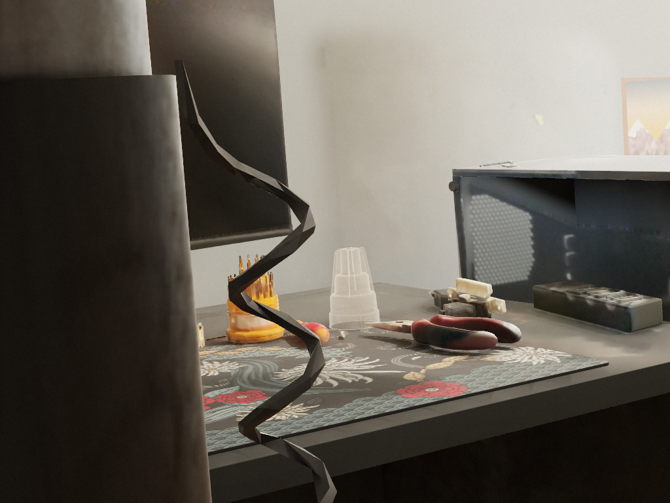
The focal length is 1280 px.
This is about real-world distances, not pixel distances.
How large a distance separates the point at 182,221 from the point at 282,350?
645mm

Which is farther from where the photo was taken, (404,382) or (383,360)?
(383,360)

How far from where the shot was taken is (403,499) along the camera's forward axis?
5.020ft

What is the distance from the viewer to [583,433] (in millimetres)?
1237

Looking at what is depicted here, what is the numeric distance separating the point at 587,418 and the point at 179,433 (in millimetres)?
775

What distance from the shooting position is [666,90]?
72.58 inches

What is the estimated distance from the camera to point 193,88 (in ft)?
4.29

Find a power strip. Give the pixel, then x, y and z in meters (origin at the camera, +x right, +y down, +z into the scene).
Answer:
(599, 308), at (0.245, 0.053, 1.186)

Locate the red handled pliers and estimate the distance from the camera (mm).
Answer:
(444, 325), 1149 mm

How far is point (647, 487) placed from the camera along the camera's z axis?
1171 mm

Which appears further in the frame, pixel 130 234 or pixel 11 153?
pixel 130 234

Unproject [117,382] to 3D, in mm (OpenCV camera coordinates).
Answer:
(-84, 51, 494)

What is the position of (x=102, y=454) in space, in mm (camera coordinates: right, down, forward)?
(-89, 78, 491)

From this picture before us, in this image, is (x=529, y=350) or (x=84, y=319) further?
(x=529, y=350)

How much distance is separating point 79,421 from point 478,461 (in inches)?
37.56

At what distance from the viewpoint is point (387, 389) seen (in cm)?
98.9

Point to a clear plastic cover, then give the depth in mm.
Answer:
(353, 305), 1242 mm

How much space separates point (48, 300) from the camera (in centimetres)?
47.6

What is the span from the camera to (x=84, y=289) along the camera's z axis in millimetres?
483

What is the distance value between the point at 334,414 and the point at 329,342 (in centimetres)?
27.4
